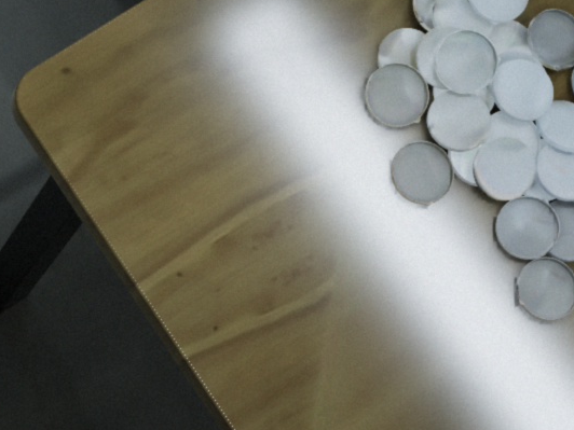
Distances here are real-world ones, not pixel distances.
The vector from the spot at pixel column 570, row 148 to the spot at pixel column 44, row 64 has a length of 0.45m.
As the crow flies, the spot at pixel column 335, row 225 to the spot at pixel column 571, row 336 is 0.22m.
Taking depth into account, the spot at pixel column 103, row 40 and the spot at pixel column 349, row 157 are 0.23m apart.
The depth of the spot at pixel column 44, row 64 is 2.33m.
Along the camera's viewing axis, the spot at pixel column 571, row 336 is 2.39m out.
